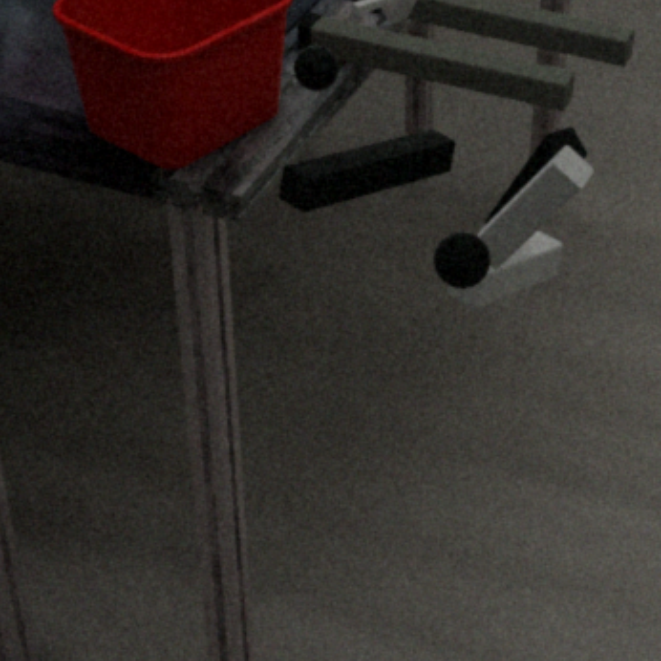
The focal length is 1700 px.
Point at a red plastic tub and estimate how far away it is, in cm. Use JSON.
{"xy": [201, 73], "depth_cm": 148.1}
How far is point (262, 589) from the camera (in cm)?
217.8
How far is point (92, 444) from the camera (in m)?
2.366
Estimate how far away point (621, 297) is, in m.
2.713
